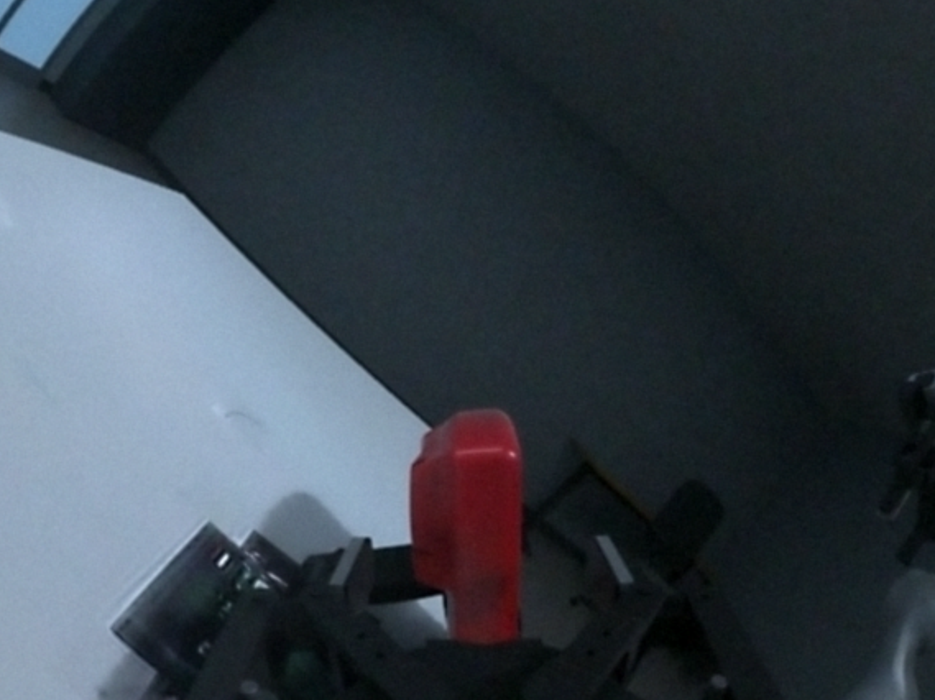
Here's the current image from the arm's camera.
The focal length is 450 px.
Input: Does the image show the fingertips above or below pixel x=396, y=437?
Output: The fingertips appear below pixel x=396, y=437 in the image.
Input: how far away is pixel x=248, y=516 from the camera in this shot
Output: Approximately 232 mm.
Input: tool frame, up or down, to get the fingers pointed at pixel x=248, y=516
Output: In the gripper frame, pointing straight at pixel x=248, y=516 requires the gripper to move down.
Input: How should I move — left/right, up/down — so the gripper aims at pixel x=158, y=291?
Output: About 295 mm to the left and 122 mm up.
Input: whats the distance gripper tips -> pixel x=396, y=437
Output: Around 402 mm, I'd say.
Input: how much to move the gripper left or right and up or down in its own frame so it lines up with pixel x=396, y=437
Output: The alignment correction needed for pixel x=396, y=437 in the tool frame is 100 mm to the left and 63 mm down.
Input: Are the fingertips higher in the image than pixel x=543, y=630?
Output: Yes.
